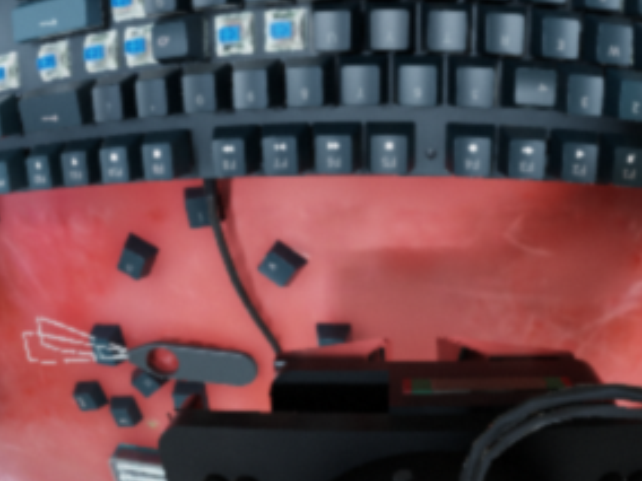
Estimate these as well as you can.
Q1. the depth at the dark grey keycap puller seen at (204, 364)? (in mm) Format: JSON
A1. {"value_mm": 287}

Q2. Based on this photo, what's the distance between the dark grey keycap puller seen at (204, 364) and pixel (125, 190)? (in mm) Format: JSON
A2. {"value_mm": 99}

Q3. What depth would a depth sensor at the camera report for pixel (179, 396)? (in mm) Format: JSON
A3. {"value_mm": 296}

Q4. Along the viewing direction, how far away is pixel (170, 233)? (in mm) Format: JSON
A4. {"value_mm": 268}

Q5. How long would a straight line from pixel (541, 111) to pixel (421, 143) be? (in mm) Format: JSON
A5. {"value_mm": 47}

Q6. Can you see whether pixel (263, 44) or pixel (335, 258) is farther from the camera? Format: JSON
A6. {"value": "pixel (335, 258)"}

Q7. Camera-to-pixel (541, 111) range? (in mm) Format: JSON
A7. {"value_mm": 195}

